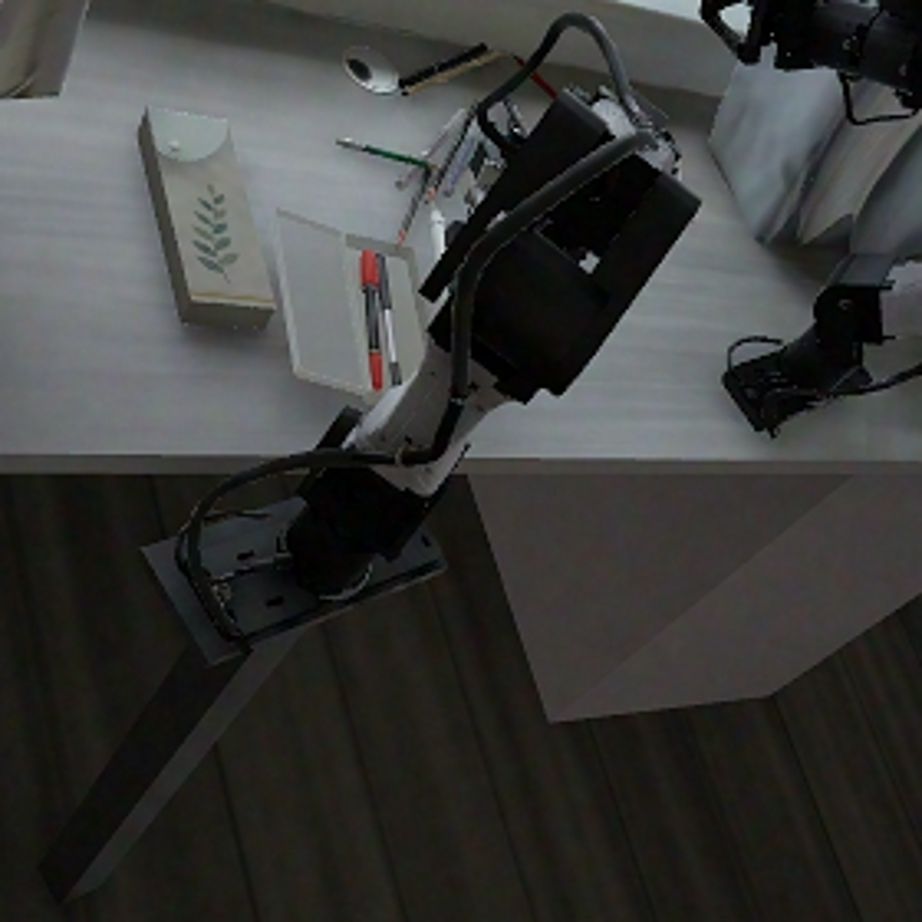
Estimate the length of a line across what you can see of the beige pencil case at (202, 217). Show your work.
Actual size: about 7.7 cm
Edge pixels: (158, 228), (249, 207)
Size in pixels = sqrt((249 - 158)^2 + (228 - 207)^2) = 93 px
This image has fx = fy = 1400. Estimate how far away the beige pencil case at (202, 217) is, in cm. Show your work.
Distance = focal length * actual size / size in pixels = 1400 * 7.7 / 93 = 115.9 cm
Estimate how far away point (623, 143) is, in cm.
65.3
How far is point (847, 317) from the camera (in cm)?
131.4
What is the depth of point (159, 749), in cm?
125.5
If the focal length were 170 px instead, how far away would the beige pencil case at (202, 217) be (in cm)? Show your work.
Distance = focal length * actual size / size in pixels = 170 * 7.7 / 93 = 14.1 cm
